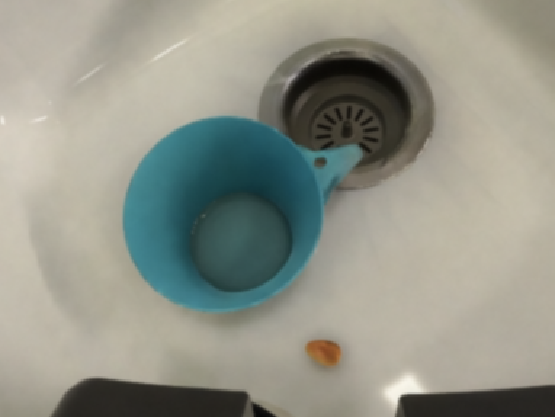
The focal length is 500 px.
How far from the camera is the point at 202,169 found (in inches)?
10.68

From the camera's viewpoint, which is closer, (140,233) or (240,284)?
(140,233)

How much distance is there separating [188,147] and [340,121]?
0.14 metres

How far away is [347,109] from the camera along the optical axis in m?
0.36

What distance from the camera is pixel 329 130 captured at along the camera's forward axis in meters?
0.35

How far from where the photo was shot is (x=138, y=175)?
9.68 inches

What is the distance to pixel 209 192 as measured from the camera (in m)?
0.29

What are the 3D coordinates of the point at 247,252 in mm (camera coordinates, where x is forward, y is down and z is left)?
(286, 25, 17)

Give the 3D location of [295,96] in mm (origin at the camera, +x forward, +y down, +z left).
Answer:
(343, -77, -12)

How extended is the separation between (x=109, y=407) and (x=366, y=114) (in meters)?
0.33

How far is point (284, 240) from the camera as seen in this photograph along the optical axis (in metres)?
0.28

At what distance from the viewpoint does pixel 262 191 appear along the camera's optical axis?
11.32 inches

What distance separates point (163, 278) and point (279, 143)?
0.09 metres

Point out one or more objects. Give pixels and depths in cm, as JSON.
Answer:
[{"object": "teal cup", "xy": [220, 202], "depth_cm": 29.7}]

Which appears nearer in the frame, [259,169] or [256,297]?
[256,297]

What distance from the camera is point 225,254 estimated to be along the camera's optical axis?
0.29 m

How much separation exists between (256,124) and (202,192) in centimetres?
5.9
